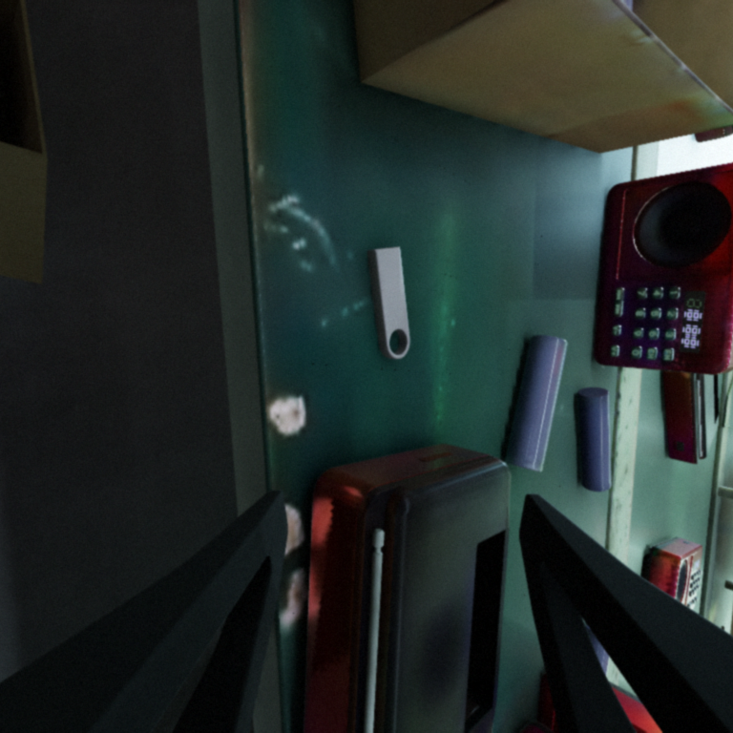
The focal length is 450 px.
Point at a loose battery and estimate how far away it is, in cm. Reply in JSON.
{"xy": [596, 419], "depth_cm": 27.2}
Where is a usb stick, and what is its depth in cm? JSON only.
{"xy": [394, 296], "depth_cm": 15.4}
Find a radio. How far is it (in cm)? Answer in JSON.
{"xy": [391, 525], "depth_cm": 12.4}
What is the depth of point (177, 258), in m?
0.81
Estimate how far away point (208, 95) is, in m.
0.13
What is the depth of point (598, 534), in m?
0.33
